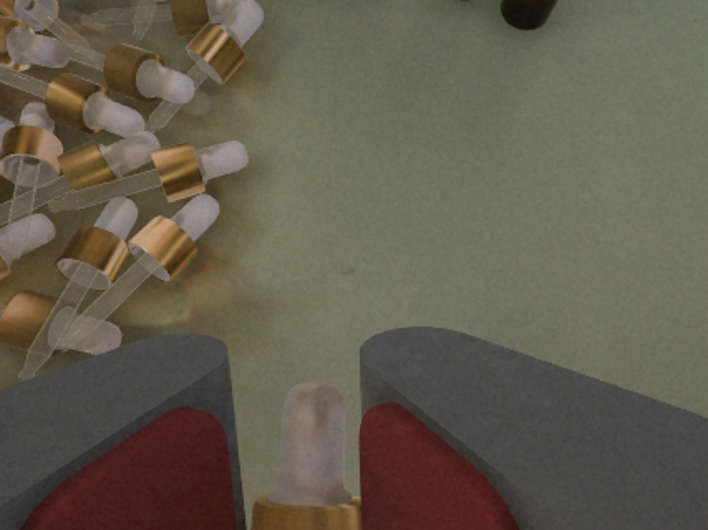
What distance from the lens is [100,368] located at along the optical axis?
0.073 metres

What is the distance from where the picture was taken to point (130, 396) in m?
0.065

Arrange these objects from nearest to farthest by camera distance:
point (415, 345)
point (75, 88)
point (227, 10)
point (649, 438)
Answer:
point (649, 438) → point (415, 345) → point (75, 88) → point (227, 10)

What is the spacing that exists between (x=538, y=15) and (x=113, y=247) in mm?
203

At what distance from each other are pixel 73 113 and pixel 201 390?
167 millimetres

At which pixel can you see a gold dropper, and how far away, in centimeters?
[96, 245], 17.0 centimeters

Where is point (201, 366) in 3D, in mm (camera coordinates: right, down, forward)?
(-22, 14, 72)

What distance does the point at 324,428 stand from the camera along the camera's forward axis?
0.087 meters

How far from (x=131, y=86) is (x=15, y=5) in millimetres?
64

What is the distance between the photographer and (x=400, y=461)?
0.200ft

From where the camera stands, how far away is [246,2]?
209mm

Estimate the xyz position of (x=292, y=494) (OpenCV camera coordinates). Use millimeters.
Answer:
(-10, 38, 84)

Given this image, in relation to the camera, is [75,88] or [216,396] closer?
[216,396]

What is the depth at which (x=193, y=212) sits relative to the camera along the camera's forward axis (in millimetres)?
185

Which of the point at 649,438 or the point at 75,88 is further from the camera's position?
the point at 75,88

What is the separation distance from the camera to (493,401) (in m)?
0.061

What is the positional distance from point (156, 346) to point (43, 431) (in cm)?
2.3

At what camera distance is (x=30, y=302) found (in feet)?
0.543
